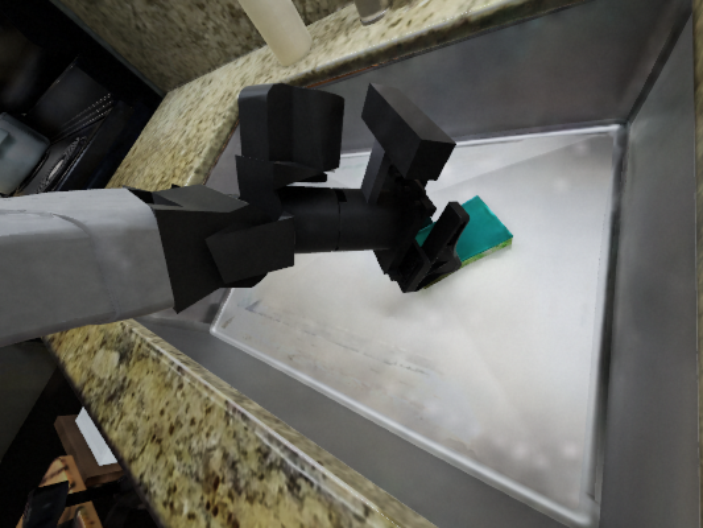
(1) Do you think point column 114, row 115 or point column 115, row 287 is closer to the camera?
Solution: point column 115, row 287
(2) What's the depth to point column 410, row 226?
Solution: 21.4 cm
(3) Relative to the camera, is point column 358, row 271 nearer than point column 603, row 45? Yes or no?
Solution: no
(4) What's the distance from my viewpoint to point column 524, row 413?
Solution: 23.4 cm
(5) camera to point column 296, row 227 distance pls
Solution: 19.6 cm
